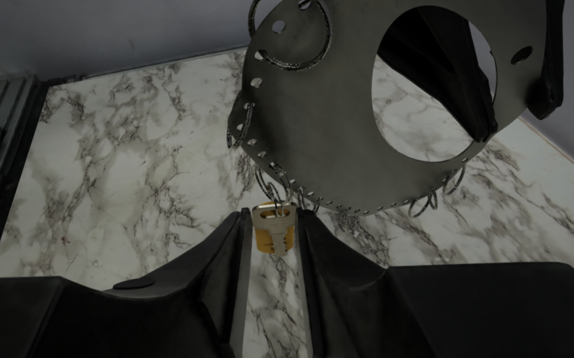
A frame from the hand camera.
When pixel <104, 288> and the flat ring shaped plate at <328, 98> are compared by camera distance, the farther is pixel <104, 288>.
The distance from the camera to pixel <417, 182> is 20.3 cm.
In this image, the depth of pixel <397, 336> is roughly 3.6 cm.
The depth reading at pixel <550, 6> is 14.1 cm.
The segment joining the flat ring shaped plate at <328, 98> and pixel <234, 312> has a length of 7.9 cm.
